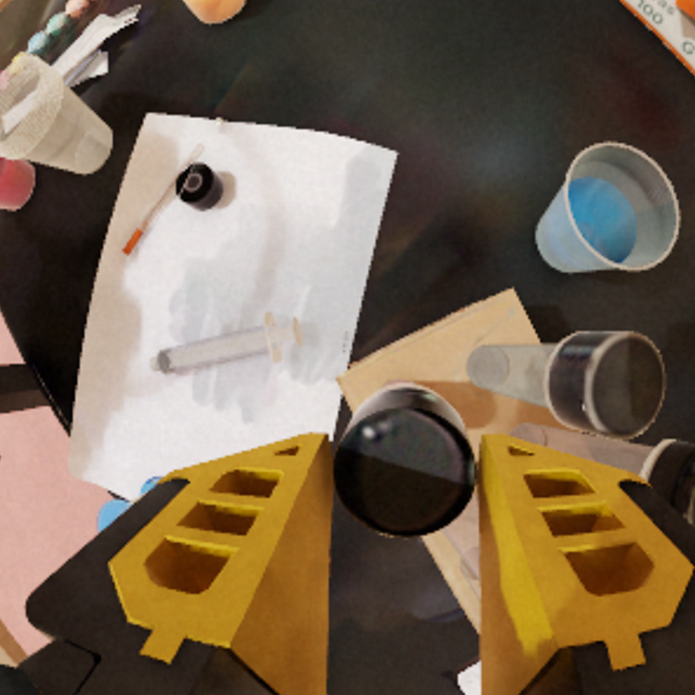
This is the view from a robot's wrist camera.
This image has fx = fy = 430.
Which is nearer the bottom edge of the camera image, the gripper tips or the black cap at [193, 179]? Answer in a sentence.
The gripper tips are closer to the bottom edge than the black cap at [193, 179].

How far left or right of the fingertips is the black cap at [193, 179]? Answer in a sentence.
I'd say 14.8 centimetres left.

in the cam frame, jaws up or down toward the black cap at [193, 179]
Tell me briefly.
Up, in the image.

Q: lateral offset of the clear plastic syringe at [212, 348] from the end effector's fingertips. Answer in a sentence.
It's 12.7 centimetres left.

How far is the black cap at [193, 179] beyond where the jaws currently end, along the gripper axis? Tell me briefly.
Around 20.3 centimetres to go.

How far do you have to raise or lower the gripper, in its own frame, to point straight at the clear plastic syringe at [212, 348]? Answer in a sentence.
Go 6.8 centimetres down.

